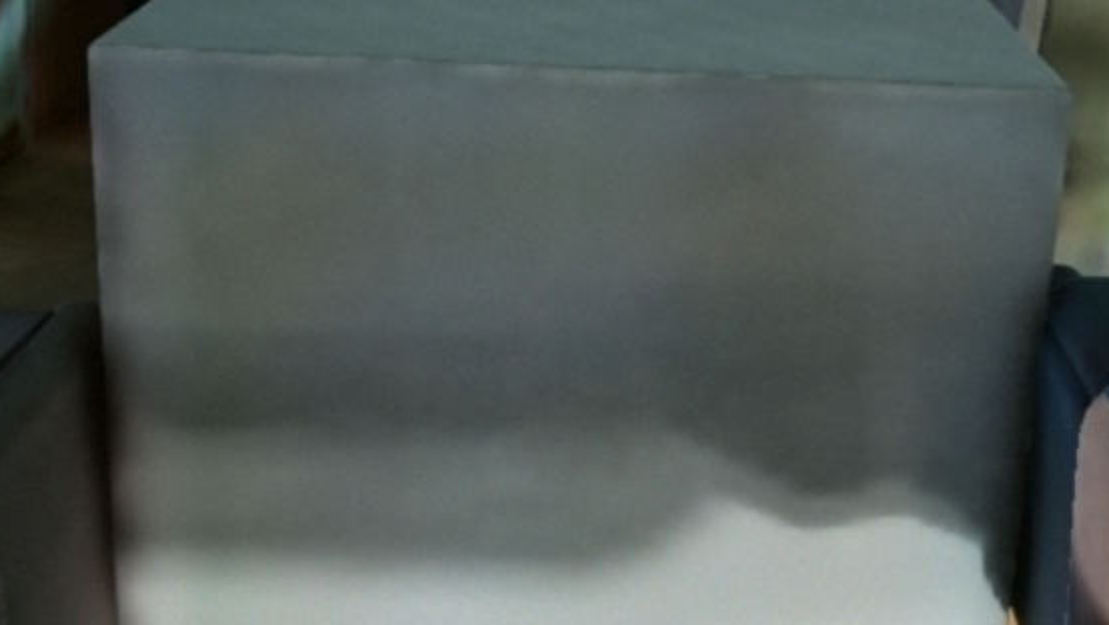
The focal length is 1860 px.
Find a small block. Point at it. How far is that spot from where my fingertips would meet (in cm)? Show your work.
Where the fingertips would meet: at (574, 430), depth ≈ 13.3 cm
Small block: at (663, 513), depth ≈ 12.0 cm
Ahead = object depth - fingertip depth = 12.0 - 13.3 = -1.3 cm
Right of the fingertips ≈ 0.6 cm
Down from the fingertips ≈ 0.4 cm
Total distance = √(ahead² + right² + down²) = √((-1.3)² + 0.6² + 0.4²) = 1.5 cm
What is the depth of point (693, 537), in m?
0.120
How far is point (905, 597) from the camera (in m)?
0.122
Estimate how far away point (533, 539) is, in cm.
12.0
